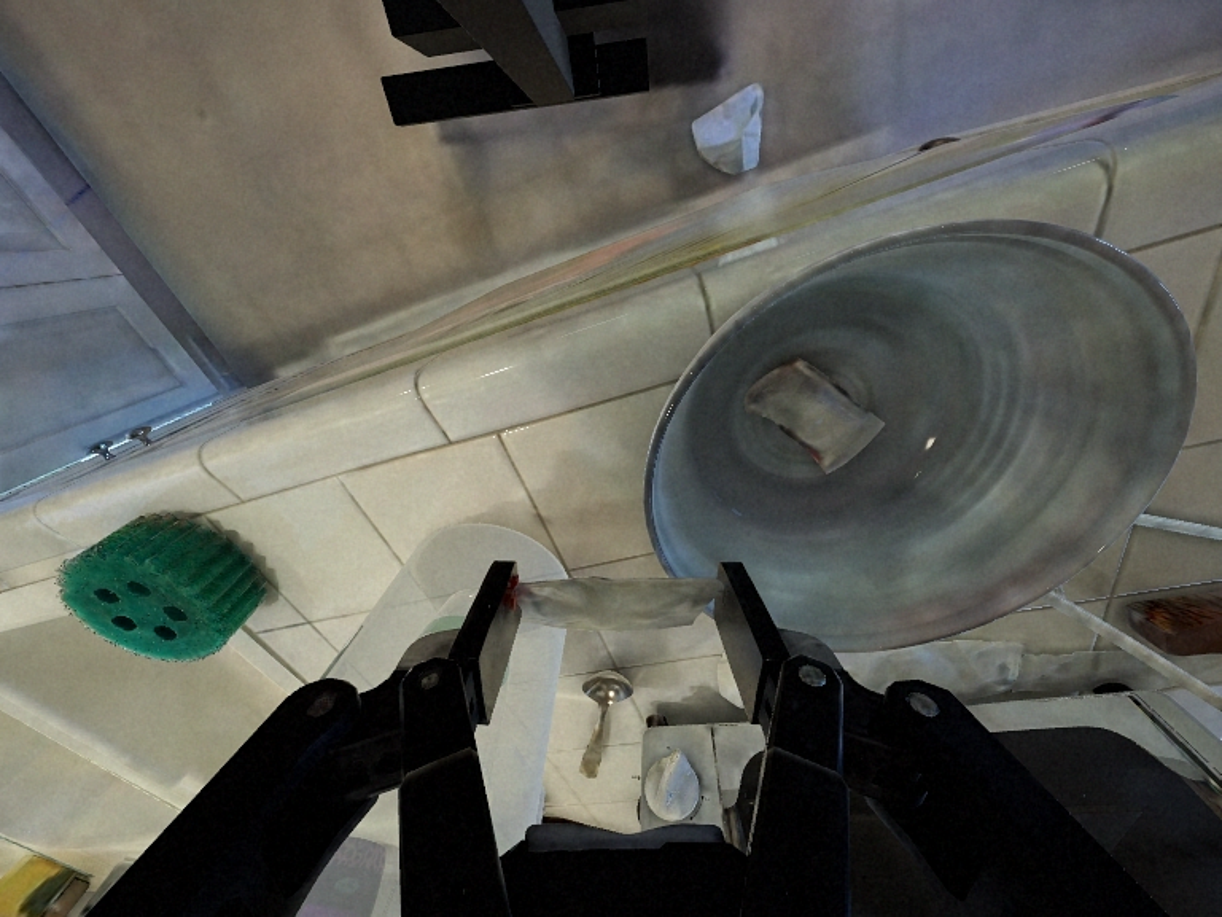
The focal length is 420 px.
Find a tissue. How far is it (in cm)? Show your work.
Pixel: (737, 123)
Endpoints: (692, 125), (760, 129)
Size in pixels = sqrt((760 - 692)^2 + (129 - 125)^2) = 68 px
Actual size ≈ 13.6 cm
Depth = focal length * actual size / size in pixels = 420 * 13.6 / 68 = 84.0 cm
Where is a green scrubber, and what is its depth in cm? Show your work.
Pixel: (206, 591)
Endpoints: (109, 644), (208, 527)
Size in pixels = sqrt((208 - 109)^2 + (644 - 527)^2) = 153 px
Actual size ≈ 10.5 cm
Depth = focal length * actual size / size in pixels = 420 * 10.5 / 153 = 28.8 cm
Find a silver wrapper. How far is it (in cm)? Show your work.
Pixel: (568, 599)
Endpoints: (512, 602), (706, 605)
Size in pixels = sqrt((706 - 512)^2 + (605 - 602)^2) = 194 px
Actual size ≈ 6.0 cm
Depth = focal length * actual size / size in pixels = 420 * 6.0 / 194 = 13.0 cm
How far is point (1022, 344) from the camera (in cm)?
16.2
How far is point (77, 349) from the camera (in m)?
0.90
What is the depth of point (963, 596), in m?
0.19
